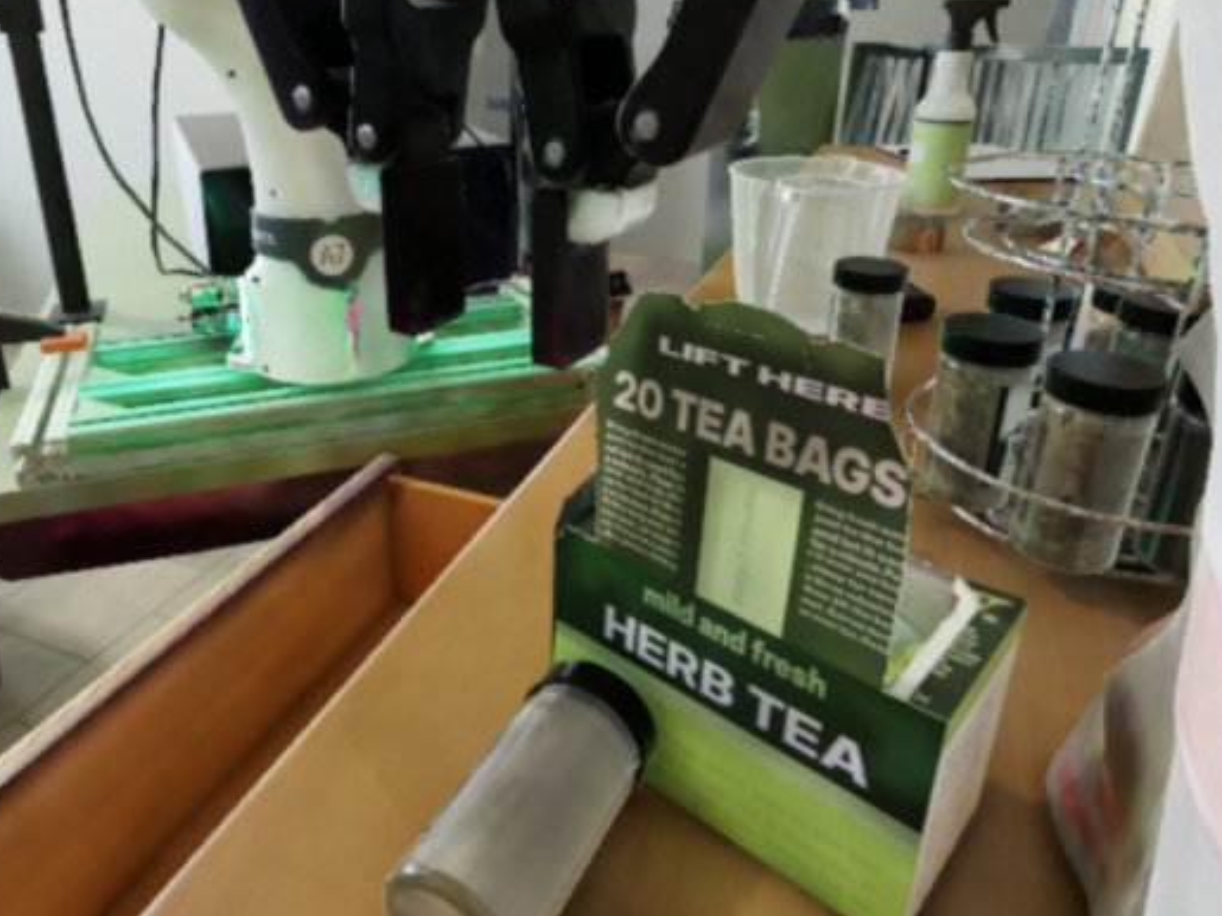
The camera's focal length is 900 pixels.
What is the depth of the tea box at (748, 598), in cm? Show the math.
Physical size ≈ 14.2 cm
Edges: (552, 545), (1012, 669)
Size in pixels = √((1012 - 552)² + (669 - 545)²) = 476 px
Distance = focal length · physical size / size in pixels = 900 · 14.2 / 476 = 26.8 cm
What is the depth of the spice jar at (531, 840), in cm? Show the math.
Physical size ≈ 4.2 cm
Edges: (460, 784), (580, 878)
Size in pixels = √((580 - 460)² + (878 - 784)²) = 152 px
Distance = focal length · physical size / size in pixels = 900 · 4.2 / 152 = 24.9 cm
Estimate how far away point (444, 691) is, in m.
0.347
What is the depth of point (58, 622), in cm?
174.5
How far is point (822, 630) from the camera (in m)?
0.242
